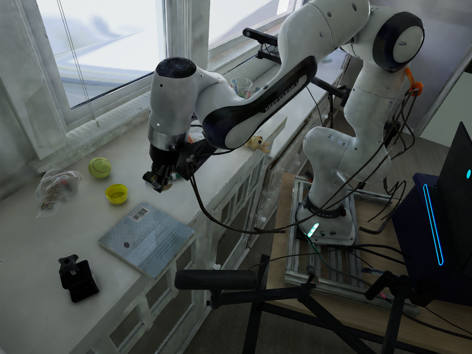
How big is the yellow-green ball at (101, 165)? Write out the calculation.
Actual span ≈ 6.2 cm
Endpoints: (92, 175), (107, 160)
Span in the image = sqrt((107 - 92)^2 + (175 - 160)^2) = 21 px
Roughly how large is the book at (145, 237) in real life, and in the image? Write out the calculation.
Actual span ≈ 16.3 cm
Endpoints: (129, 263), (162, 212)
Span in the image = sqrt((162 - 129)^2 + (263 - 212)^2) = 61 px
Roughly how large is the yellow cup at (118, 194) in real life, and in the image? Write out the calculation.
Actual span ≈ 5.8 cm
Endpoints: (105, 194), (127, 194)
Span in the image = 127 - 105 = 22 px
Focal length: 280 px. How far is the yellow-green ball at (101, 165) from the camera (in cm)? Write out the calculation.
Depth = focal length * actual span / span in the image = 280 * 6.2 / 21 = 82.7 cm
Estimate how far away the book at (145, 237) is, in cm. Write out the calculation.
Depth = focal length * actual span / span in the image = 280 * 16.3 / 61 = 74.8 cm
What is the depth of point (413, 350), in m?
1.527
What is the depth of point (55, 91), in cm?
81.6
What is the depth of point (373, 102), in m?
0.701
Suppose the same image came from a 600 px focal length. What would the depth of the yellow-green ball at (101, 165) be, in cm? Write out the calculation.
Depth = focal length * actual span / span in the image = 600 * 6.2 / 21 = 177.1 cm
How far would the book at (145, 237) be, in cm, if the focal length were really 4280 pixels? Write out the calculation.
Depth = focal length * actual span / span in the image = 4280 * 16.3 / 61 = 1143.7 cm
